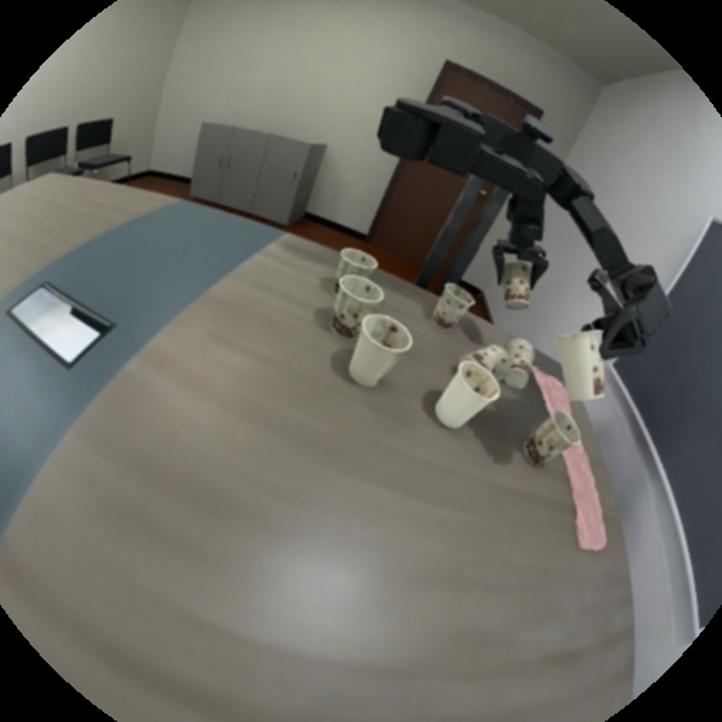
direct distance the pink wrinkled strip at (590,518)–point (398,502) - 42.1 centimeters
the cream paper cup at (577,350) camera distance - 32.9 centimeters
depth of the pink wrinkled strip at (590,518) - 40.4 centimeters
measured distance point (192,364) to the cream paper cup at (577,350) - 52.6 centimeters
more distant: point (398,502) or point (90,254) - point (90,254)
